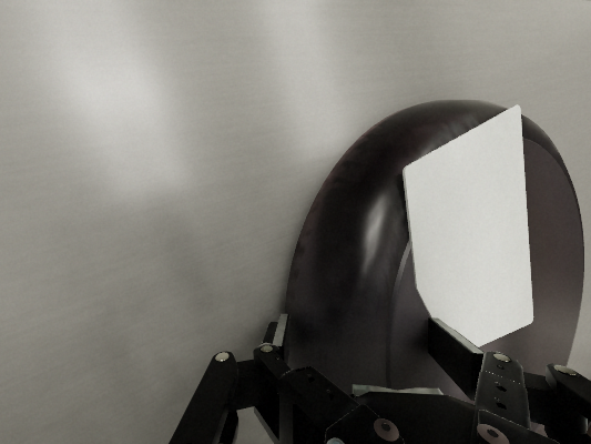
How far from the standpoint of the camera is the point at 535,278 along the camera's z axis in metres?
0.190

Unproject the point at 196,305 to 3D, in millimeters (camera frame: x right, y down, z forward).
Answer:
(-59, 50, 130)

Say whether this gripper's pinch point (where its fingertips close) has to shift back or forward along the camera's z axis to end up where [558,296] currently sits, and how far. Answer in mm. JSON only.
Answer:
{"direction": "forward", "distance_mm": 58}

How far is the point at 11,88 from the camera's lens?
9.5 centimetres

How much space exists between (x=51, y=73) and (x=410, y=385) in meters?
0.249

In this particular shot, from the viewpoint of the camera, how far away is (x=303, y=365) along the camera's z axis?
138mm

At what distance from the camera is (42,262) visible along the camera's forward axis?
0.335 feet

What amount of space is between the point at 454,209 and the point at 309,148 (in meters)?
0.101

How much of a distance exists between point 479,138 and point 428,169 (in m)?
0.054

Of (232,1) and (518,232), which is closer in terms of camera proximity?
(232,1)

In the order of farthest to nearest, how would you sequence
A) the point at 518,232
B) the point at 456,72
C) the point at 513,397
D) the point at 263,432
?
the point at 456,72 → the point at 518,232 → the point at 263,432 → the point at 513,397

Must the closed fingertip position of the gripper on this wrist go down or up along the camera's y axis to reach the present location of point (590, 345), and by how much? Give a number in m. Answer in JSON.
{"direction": "down", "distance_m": 0.152}

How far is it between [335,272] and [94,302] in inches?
4.99

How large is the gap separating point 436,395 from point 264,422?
0.213 ft

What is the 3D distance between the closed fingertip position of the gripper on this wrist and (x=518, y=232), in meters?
0.148

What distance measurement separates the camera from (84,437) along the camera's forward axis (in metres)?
0.112

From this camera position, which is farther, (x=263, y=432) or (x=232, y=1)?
(x=263, y=432)

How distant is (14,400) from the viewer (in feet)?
0.331

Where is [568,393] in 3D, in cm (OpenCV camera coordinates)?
(9.5, 6.0, 7.7)

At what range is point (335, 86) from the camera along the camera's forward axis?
160mm

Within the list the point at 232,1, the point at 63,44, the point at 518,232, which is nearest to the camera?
the point at 63,44

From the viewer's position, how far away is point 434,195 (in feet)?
0.430

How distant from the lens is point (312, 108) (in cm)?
15.3

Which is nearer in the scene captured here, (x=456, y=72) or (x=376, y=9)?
(x=376, y=9)

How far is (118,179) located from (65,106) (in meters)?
0.038

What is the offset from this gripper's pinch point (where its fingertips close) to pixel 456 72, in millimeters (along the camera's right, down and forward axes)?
(114, -212, 59)

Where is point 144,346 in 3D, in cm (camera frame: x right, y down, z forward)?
(-8.4, 6.9, 12.1)
